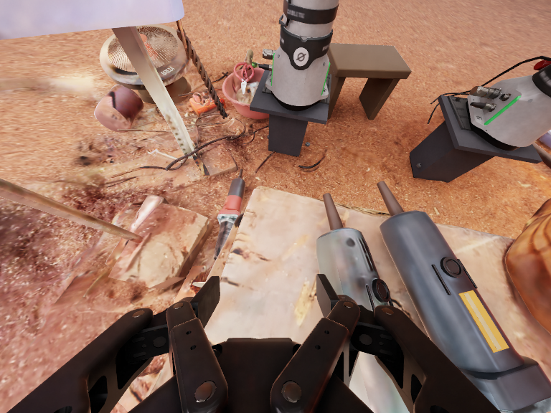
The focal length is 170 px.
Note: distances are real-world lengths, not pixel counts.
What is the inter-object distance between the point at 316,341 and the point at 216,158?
683 mm

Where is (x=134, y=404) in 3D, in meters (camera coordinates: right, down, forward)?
(-0.280, 0.394, 0.337)

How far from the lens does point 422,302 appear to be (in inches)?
7.41

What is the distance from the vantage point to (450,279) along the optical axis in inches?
6.93

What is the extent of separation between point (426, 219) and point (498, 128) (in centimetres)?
53.5

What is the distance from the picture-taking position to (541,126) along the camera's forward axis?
0.415m

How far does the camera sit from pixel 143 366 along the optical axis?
0.086 metres

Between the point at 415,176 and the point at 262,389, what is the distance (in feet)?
2.870

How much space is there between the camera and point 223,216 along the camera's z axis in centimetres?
47.0

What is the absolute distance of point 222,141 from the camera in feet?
2.315

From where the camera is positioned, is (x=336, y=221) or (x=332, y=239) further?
(x=336, y=221)

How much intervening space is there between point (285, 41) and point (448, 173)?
2.397 feet

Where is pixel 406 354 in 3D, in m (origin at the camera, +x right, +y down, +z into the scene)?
(0.053, 0.060, 0.069)

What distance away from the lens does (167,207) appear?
477mm

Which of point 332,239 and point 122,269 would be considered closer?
point 332,239

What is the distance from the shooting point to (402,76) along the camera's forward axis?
2.200 feet

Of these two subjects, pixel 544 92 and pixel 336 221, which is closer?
pixel 336 221
